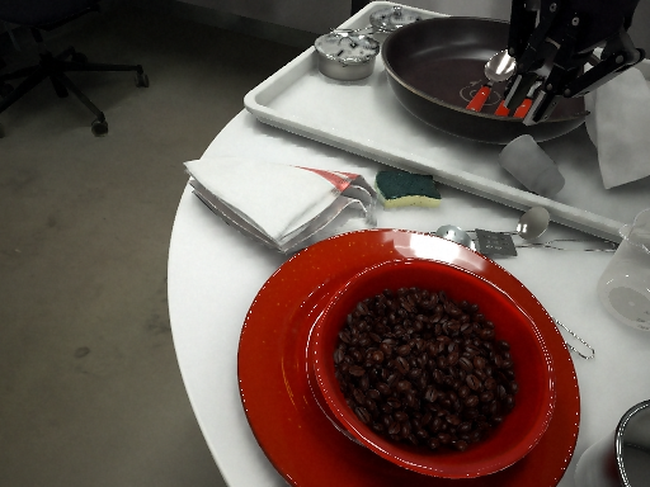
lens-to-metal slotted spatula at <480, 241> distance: 0.440 m
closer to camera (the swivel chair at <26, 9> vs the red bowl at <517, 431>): the red bowl
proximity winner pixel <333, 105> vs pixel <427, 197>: pixel <427, 197>
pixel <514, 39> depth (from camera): 0.421 m
